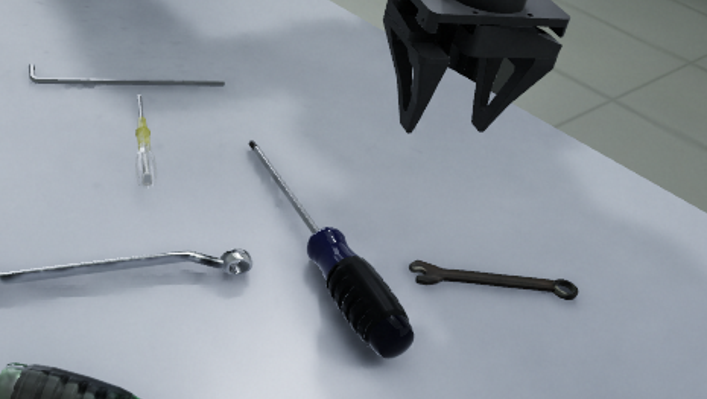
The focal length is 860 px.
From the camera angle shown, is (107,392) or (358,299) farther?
(358,299)

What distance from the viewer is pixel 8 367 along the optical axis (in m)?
0.440

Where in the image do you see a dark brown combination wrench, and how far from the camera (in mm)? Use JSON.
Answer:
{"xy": [429, 270], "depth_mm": 627}

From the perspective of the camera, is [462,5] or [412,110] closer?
[462,5]

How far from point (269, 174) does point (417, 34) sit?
193 mm

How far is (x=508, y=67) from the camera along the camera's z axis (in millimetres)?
1198

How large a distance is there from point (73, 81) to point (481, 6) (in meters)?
0.387

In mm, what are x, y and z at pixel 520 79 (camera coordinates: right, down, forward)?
(111, -79, 576)

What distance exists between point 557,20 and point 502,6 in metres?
0.041

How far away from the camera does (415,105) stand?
573 millimetres

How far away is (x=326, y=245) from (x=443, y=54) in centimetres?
15.2

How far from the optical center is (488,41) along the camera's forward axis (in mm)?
542

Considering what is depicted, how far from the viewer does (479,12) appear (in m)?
0.531

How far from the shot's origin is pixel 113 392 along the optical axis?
440mm

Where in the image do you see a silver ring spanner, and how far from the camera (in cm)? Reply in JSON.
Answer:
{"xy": [102, 267], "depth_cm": 54.9}

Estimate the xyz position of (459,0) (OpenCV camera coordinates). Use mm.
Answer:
(66, -124, 538)

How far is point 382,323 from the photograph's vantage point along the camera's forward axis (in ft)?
1.737

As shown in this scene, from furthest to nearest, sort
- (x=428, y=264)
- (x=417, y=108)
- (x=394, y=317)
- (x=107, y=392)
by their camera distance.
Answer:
1. (x=428, y=264)
2. (x=417, y=108)
3. (x=394, y=317)
4. (x=107, y=392)

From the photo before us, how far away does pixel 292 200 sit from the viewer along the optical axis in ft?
2.126
